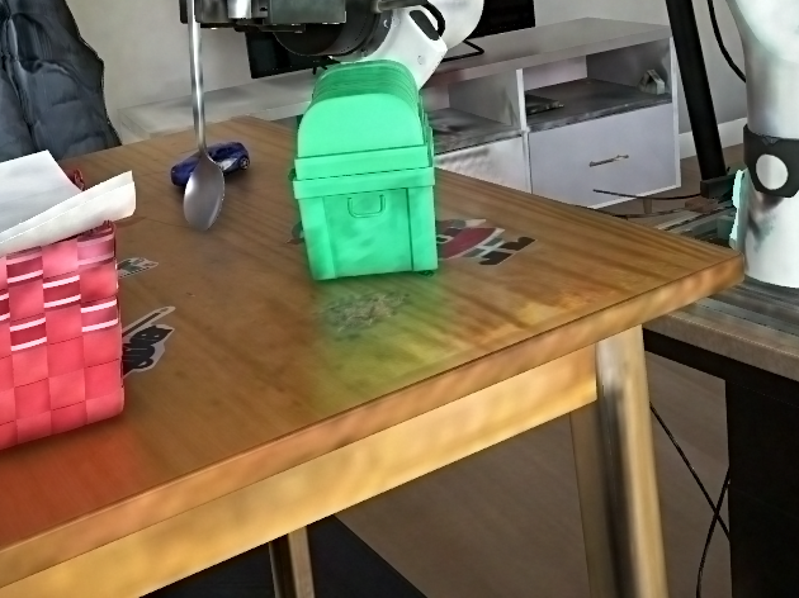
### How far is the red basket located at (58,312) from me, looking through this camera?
about 450 millimetres

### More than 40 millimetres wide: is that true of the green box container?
yes

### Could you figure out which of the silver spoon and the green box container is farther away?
the silver spoon

